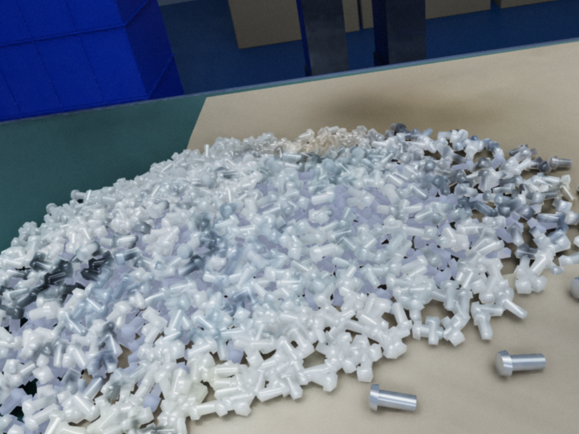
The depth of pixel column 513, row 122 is 8.6 in.
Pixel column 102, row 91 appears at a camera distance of 69.3 in.
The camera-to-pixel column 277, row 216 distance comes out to 6.5 in.
